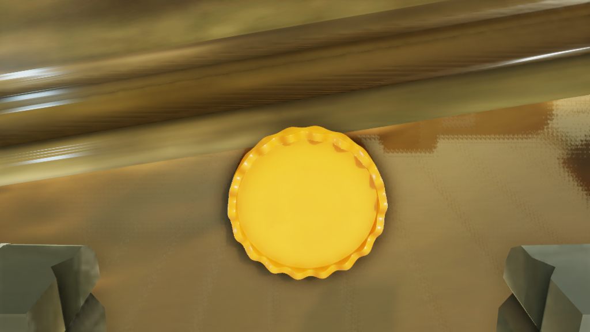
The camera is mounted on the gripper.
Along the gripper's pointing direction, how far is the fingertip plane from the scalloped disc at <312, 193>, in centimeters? 3.8 cm from the fingertips.
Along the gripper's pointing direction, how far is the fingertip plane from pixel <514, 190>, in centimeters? 4.2 cm from the fingertips.
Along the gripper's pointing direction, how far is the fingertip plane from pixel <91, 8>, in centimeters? 5.5 cm from the fingertips.
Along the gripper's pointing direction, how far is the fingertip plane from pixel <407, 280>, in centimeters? 4.2 cm from the fingertips.
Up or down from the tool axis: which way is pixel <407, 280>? Shift down.
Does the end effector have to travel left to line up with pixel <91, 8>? yep
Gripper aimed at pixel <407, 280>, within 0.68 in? nope
